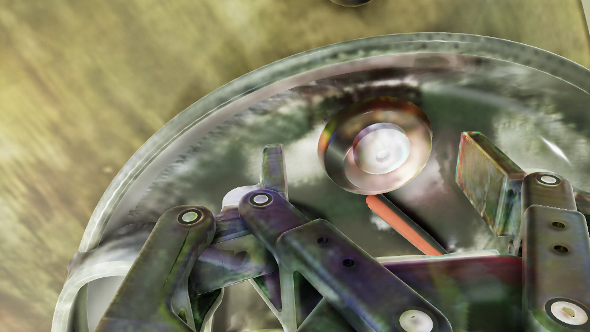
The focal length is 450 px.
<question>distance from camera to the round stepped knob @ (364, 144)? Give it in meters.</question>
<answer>about 0.165 meters</answer>
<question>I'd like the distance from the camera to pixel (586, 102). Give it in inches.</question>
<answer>about 6.5 inches</answer>
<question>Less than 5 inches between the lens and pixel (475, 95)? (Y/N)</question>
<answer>N</answer>
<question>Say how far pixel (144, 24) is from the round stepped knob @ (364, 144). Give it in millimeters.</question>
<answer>about 101 millimeters</answer>
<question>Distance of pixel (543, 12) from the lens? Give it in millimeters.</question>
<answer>about 194 millimeters</answer>
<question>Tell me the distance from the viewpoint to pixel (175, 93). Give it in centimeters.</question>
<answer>about 19.3 centimeters</answer>
